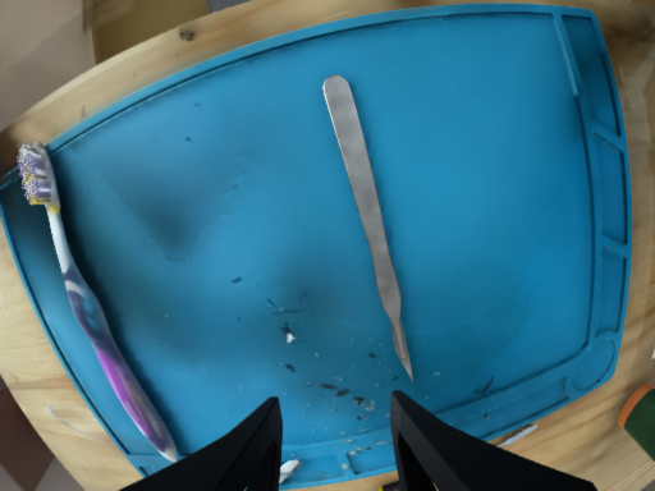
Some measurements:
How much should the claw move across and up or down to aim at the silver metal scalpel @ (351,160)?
right by 7 mm, up by 81 mm
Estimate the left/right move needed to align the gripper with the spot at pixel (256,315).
left by 35 mm
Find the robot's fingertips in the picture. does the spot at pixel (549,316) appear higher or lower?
higher
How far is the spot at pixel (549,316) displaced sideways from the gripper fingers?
right by 119 mm
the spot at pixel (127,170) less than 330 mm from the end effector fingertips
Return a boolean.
true
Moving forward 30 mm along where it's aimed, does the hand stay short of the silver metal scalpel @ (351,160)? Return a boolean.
true
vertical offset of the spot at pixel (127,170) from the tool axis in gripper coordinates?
up by 81 mm
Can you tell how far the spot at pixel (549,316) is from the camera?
150 mm
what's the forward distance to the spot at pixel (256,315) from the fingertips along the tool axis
47 mm
